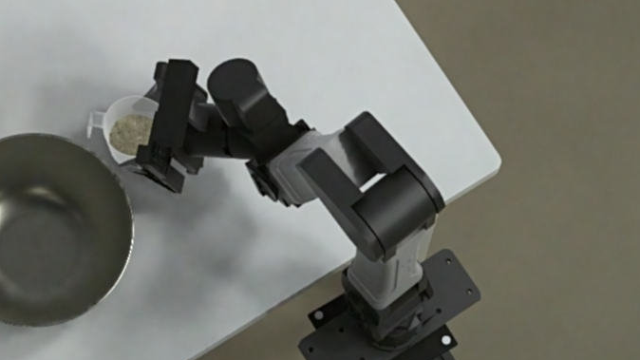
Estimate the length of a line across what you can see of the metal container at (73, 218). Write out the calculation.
Actual span ≈ 21.0 cm
Edges: (30, 133), (41, 326)
Apparent span = √((41 - 30)² + (326 - 133)²) = 193 px
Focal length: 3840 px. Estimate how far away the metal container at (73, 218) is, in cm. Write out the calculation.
Depth = focal length · actual span / apparent span = 3840 · 21.0 / 193 = 417.8 cm
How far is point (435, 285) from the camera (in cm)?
416.8
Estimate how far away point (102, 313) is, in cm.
419.1
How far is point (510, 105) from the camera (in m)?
5.042
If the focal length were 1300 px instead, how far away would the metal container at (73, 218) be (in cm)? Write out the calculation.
Depth = focal length · actual span / apparent span = 1300 · 21.0 / 193 = 141.5 cm
